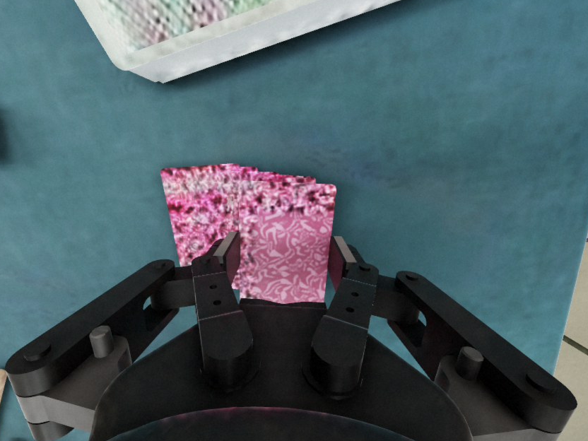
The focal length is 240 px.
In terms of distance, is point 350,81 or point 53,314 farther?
point 53,314

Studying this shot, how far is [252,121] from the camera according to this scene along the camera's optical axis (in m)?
0.159

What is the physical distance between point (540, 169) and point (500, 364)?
0.167 meters

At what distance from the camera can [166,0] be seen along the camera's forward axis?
10.1cm

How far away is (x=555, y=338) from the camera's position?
21.9 centimetres

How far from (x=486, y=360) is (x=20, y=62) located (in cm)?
27.7

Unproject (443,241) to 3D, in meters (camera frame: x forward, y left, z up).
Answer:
(0.189, -0.107, -0.015)

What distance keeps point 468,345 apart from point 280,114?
147 mm

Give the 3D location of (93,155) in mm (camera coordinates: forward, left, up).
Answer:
(162, 144, 46)

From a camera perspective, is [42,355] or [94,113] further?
[94,113]

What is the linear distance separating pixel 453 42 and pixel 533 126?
74 millimetres

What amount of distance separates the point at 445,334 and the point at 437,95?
143 mm

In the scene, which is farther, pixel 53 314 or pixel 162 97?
pixel 53 314

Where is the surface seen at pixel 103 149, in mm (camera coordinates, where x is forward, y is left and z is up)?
(161, 135, 50)

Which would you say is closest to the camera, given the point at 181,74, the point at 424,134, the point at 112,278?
the point at 181,74

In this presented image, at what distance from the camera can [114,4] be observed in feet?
0.324

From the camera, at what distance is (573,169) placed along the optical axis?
176 millimetres

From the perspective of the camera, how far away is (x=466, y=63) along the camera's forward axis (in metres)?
0.154

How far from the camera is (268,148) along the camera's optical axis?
0.541 ft

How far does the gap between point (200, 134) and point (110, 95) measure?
6.3 centimetres

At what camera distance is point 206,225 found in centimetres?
17.6

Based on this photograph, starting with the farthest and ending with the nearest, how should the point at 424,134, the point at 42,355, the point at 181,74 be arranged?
the point at 424,134 > the point at 181,74 > the point at 42,355

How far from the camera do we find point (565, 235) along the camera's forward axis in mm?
191
